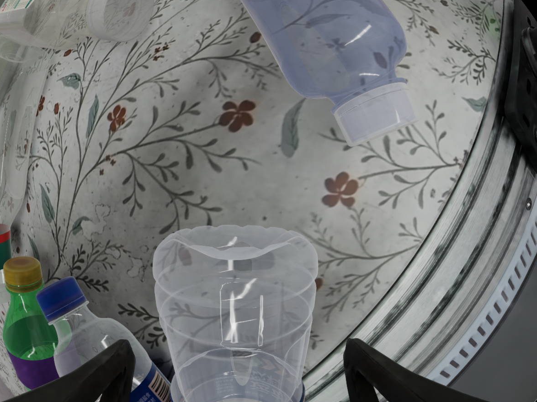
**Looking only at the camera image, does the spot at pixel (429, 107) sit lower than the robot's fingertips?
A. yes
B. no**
B. no

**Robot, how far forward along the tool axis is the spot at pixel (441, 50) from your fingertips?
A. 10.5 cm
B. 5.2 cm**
B. 5.2 cm

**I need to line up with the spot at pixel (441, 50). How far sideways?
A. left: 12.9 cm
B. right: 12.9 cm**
B. right: 12.9 cm

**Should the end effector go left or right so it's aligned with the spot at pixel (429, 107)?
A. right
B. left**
A. right

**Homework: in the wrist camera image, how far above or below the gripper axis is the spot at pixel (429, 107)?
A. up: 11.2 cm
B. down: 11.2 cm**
A. up: 11.2 cm

